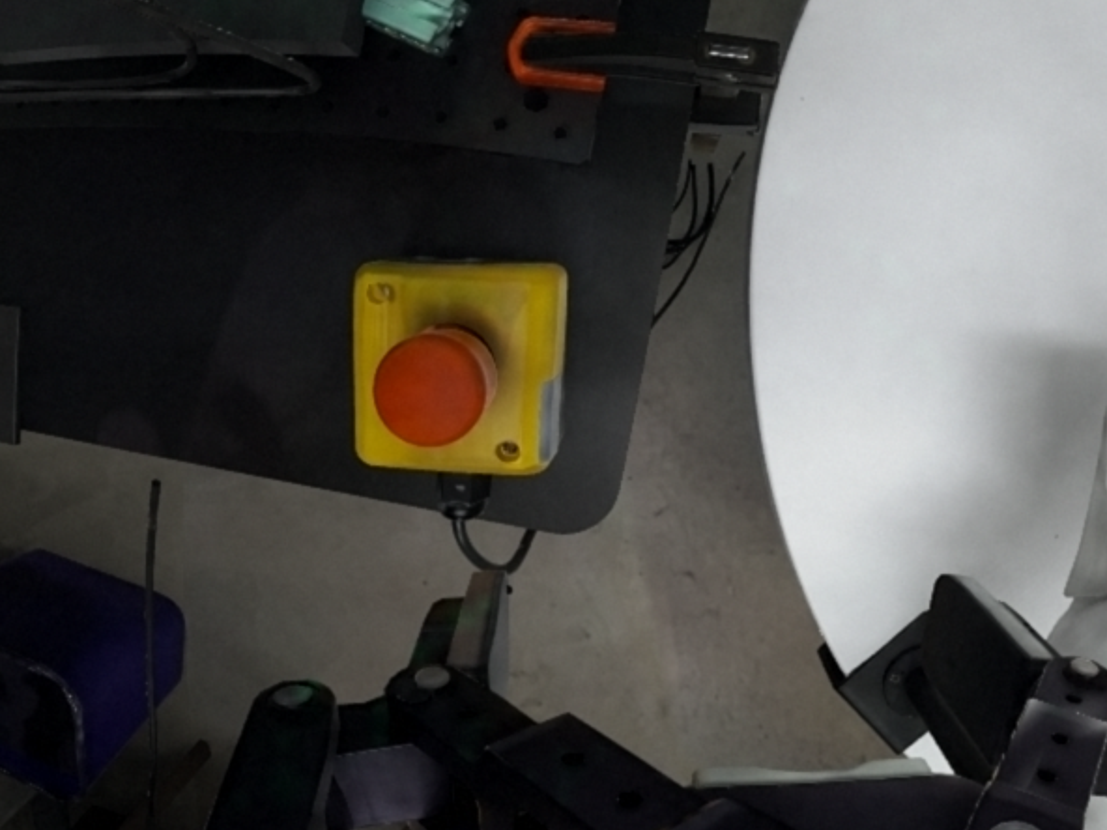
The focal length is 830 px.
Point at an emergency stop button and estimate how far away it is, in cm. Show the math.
Position in the image: (444, 367)
Opposite edges: (394, 345), (474, 426)
Span in the image = √((474 − 394)² + (426 − 345)²) = 114 px
Real span ≈ 3.6 cm
Distance = focal length × real span ÷ span in the image = 830 × 3.6 ÷ 114 = 26.2 cm
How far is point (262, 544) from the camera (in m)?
1.297
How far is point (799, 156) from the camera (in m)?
0.454
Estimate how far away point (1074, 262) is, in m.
0.456
